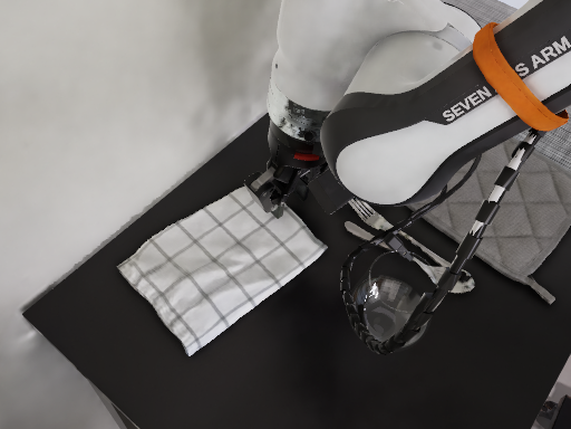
the white checkered towel at column 244, row 264 distance from lens - 26.7 in.
depth of the spot at pixel column 205, row 274 - 26.1 in.
camera-to-spot at pixel column 185, row 276 distance - 26.0 in.
which nearer the spot at pixel column 360, row 126 or the spot at pixel column 564, row 162 - The spot at pixel column 360, row 126.
the silver fork at column 381, row 225 observed depth - 28.6 in.
the white checkered towel at column 244, row 264 → the silver fork at column 381, row 225 length - 7.3 in.
distance between the spot at pixel column 332, row 240 and the spot at pixel column 564, row 162 - 14.5 in.
